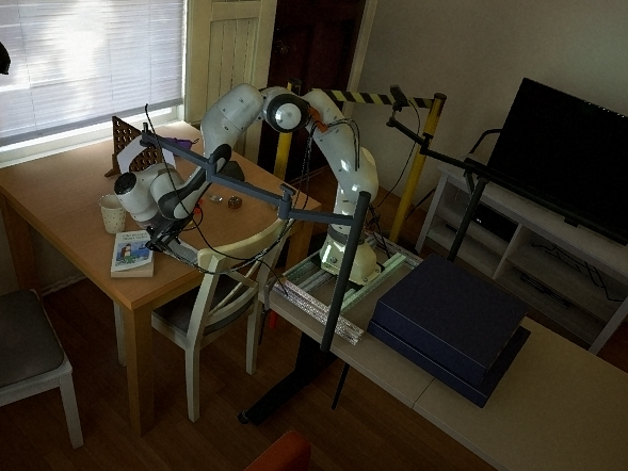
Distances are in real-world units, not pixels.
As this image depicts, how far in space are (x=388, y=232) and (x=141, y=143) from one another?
7.132 ft

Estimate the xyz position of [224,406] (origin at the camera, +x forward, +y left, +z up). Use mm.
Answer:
(2125, 373, -714)

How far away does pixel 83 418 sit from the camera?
6.497 feet

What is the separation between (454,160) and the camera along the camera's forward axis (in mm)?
1940

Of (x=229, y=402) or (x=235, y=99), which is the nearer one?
(x=235, y=99)

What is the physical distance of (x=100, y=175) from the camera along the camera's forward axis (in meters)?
2.018

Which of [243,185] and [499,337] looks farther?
[499,337]

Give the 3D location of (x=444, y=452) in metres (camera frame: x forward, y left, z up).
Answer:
(2.125, -0.546, -0.911)

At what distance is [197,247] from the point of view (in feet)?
5.784

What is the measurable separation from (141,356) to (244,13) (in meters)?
1.714

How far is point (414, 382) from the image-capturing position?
1453 millimetres

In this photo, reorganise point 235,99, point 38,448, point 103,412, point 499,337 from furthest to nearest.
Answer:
point 103,412 → point 38,448 → point 499,337 → point 235,99

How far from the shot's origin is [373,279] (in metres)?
1.719

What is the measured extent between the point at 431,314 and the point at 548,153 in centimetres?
156.1

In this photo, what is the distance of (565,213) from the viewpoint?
8.418 ft

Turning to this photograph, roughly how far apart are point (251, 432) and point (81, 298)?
1074 mm

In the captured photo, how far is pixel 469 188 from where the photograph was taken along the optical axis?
6.035 ft
